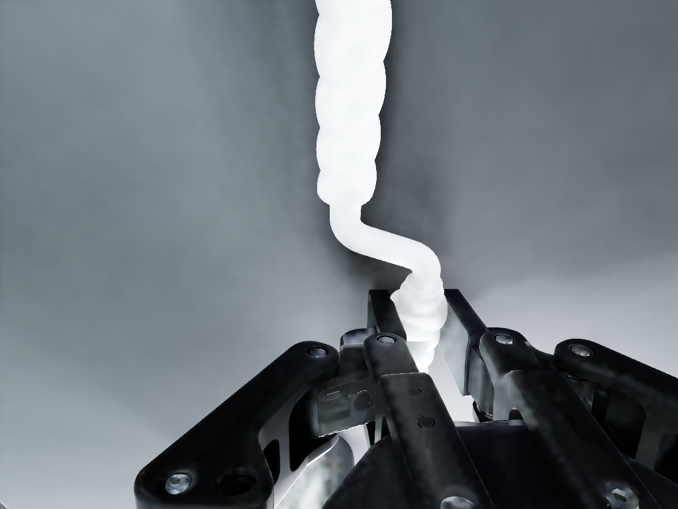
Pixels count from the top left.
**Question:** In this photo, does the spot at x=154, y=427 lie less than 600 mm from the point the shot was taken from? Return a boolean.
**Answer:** True

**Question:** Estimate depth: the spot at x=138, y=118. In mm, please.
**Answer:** Close to 125 mm.

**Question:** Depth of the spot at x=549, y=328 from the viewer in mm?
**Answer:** The spot at x=549, y=328 sits about 194 mm away.

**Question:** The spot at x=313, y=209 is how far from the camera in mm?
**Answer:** About 148 mm from the camera.

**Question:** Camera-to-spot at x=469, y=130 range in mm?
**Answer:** It's about 129 mm away.

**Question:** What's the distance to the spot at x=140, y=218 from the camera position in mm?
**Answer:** 149 mm.

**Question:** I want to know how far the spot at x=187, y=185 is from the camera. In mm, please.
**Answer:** It's 141 mm away.

